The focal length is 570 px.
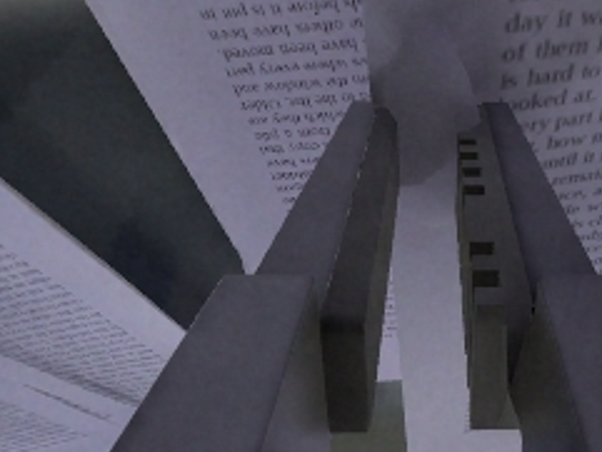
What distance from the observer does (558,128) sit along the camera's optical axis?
0.280ft

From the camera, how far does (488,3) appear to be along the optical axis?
6.7 centimetres

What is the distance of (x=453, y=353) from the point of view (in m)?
0.146

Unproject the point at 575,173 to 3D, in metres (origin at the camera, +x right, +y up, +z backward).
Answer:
(0.050, 0.009, -0.094)

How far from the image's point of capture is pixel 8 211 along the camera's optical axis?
0.654ft

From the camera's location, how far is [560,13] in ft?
0.226

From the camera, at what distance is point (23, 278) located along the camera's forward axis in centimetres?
22.9

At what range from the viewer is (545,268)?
1.62 inches

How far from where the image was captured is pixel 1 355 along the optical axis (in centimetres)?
26.5

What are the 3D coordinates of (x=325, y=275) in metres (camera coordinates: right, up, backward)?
(0.003, -0.003, -0.044)

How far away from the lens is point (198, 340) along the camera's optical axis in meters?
0.035

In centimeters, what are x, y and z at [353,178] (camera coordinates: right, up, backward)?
(0.6, 0.5, -5.8)
